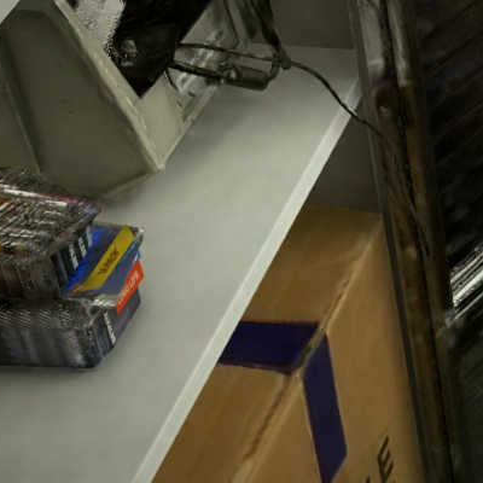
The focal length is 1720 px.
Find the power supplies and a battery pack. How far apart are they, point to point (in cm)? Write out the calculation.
Power supplies: at (226, 74), depth ≈ 114.1 cm
Battery pack: at (77, 285), depth ≈ 103.8 cm
Gap across the image ≈ 16.3 cm
Depth gap = 114.1 − 103.8 = 10.3 cm
Distance = √(gap across the image² + depth gap²) = √(16.3² + 10.3²) = 19.3 cm
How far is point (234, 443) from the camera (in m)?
1.141
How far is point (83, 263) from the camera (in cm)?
105.3
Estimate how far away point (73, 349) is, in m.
1.044
